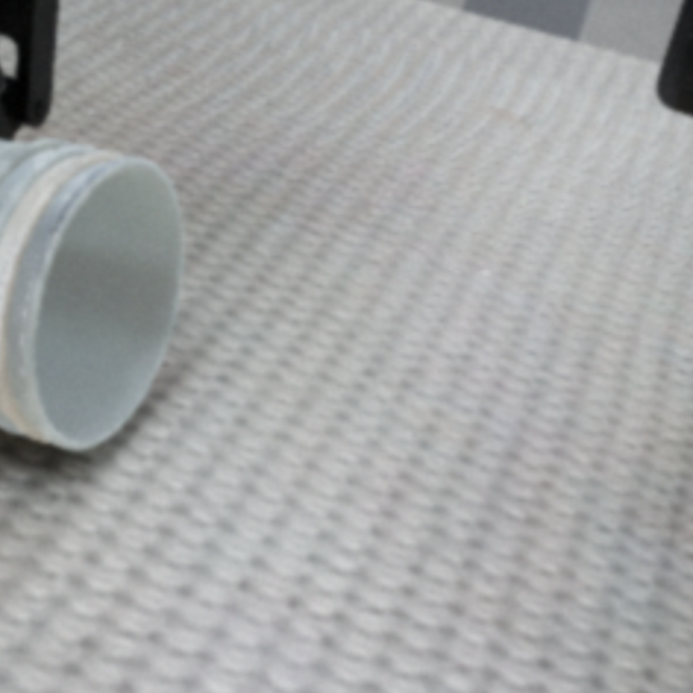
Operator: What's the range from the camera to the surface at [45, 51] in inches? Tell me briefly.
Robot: The surface at [45, 51] sits about 13.9 inches away.
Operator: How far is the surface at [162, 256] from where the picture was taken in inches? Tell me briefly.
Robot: Estimated at 13.3 inches.
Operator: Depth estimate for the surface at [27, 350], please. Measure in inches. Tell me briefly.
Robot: Maybe 10.8 inches.
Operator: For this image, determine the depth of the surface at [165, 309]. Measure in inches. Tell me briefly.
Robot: I'd say 13.4 inches.
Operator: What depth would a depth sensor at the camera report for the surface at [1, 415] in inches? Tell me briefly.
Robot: Maybe 11.7 inches.
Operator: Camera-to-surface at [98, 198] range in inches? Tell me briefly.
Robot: Looks like 13.0 inches.
